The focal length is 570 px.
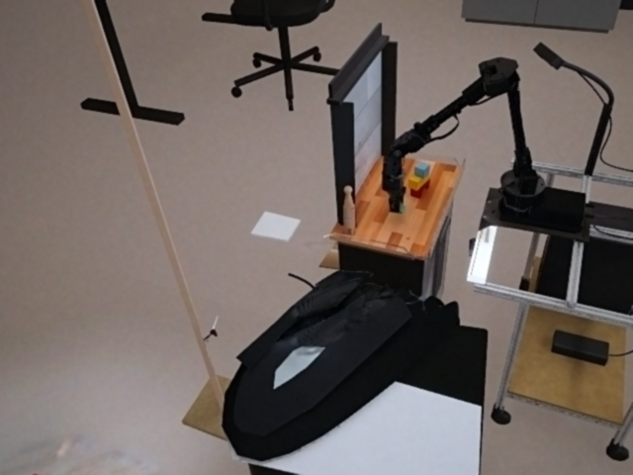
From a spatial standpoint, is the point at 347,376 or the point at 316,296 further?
the point at 316,296

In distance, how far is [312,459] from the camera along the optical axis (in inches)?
42.20

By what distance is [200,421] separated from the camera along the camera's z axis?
1683 mm

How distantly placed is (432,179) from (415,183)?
11.7 cm

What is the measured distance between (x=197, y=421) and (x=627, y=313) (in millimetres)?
1265

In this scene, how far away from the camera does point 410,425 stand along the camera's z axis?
1.109 metres

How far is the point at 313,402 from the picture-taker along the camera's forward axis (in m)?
1.115

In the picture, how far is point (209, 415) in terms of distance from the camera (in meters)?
1.695

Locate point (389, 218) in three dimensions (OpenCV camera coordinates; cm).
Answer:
(19.1, -5.1, 150.0)

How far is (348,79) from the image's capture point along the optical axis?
131.2 cm

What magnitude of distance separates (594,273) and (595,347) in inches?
7.87

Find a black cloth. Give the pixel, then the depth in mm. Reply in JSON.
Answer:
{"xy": [337, 337], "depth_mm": 1216}

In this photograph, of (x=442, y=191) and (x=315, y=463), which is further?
(x=442, y=191)

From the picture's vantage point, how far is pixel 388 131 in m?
1.651

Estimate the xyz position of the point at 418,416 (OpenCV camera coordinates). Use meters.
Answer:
(0.201, 0.350, 1.122)

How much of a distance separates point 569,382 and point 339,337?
0.709 meters

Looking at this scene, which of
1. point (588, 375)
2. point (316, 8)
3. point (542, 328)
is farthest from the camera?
point (316, 8)

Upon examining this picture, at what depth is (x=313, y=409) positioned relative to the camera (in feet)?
3.672
